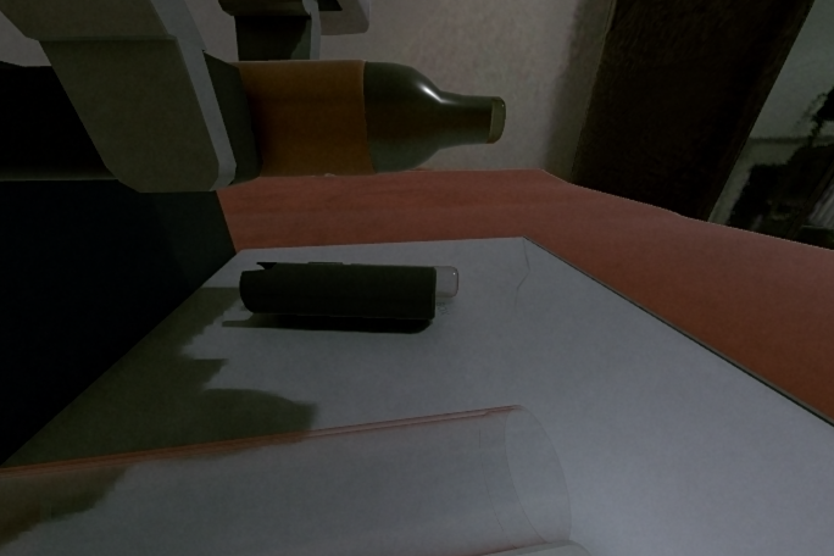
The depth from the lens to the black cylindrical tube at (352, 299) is 12.7cm.
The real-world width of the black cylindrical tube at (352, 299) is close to 2.5cm.
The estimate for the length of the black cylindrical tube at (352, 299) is 9.0cm.
